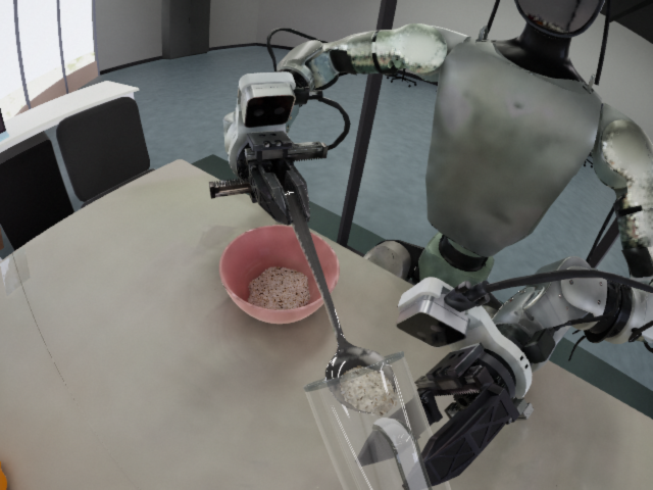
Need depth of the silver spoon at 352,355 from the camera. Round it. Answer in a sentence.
It's 19 centimetres away.
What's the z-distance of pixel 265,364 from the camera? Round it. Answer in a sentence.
The camera is 31 centimetres from pixel 265,364.
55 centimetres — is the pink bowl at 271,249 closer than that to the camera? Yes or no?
yes
